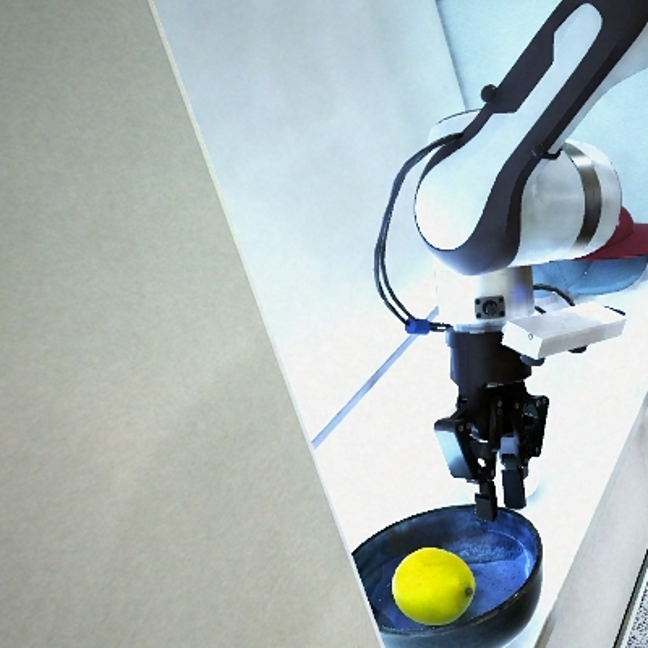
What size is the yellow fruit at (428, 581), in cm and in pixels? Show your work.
Real size ≈ 6.8 cm
Opposite edges: (405, 558), (461, 615)
Apparent size = √((461 − 405)² + (615 − 558)²) = 80 px
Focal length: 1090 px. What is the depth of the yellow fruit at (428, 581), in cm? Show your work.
Distance = focal length × real size ÷ apparent size = 1090 × 6.8 ÷ 80 = 92.7 cm
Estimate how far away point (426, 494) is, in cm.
121.1
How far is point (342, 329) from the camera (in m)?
1.388
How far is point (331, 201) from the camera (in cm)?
139.6
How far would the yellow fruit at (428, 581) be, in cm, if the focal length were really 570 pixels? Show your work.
Distance = focal length × real size ÷ apparent size = 570 × 6.8 ÷ 80 = 48.5 cm
